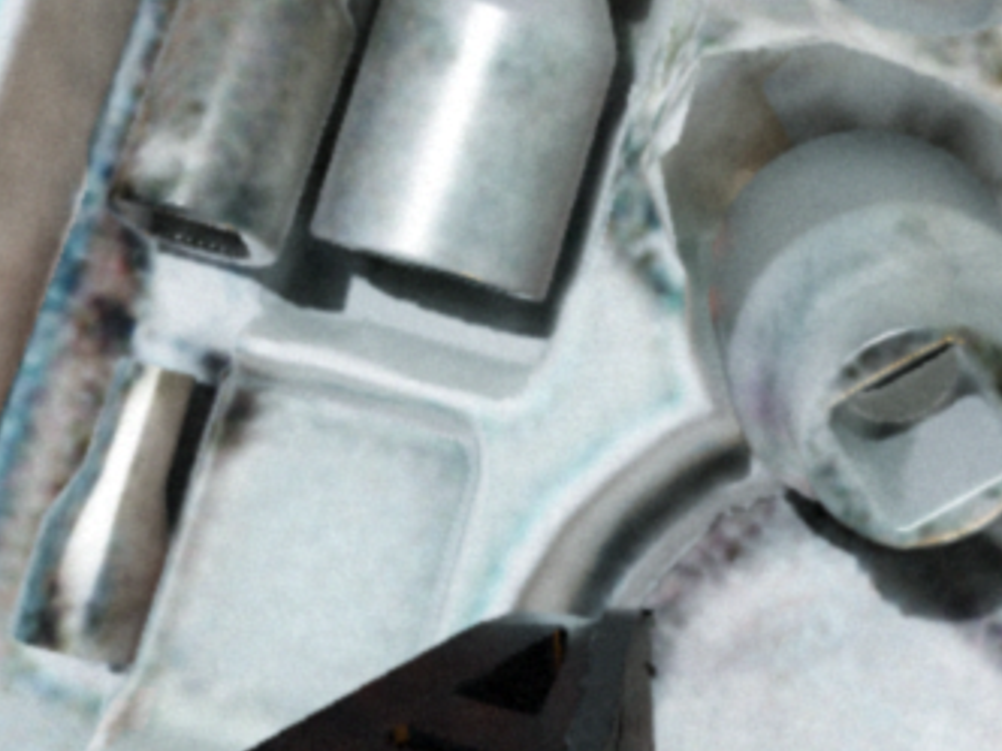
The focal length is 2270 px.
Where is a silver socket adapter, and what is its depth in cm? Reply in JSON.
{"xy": [451, 173], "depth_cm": 11.7}
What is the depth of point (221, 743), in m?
0.12
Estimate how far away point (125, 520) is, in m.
0.12
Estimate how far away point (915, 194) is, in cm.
11.6
